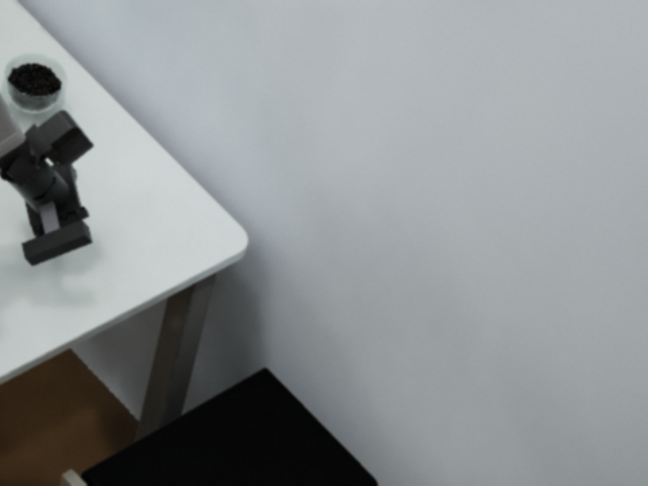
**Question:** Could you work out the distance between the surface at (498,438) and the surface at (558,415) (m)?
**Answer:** 0.15 m.

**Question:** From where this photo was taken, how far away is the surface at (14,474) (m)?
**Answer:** 4.66 m.

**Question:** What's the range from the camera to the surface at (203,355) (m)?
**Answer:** 4.55 m.

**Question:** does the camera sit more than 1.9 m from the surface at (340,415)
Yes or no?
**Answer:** Yes.

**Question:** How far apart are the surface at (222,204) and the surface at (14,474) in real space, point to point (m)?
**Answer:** 0.62 m.

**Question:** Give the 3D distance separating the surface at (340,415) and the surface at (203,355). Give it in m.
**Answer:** 0.32 m.

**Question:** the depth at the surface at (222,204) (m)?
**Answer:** 4.34 m.

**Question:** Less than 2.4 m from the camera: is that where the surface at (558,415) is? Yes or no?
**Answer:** No.

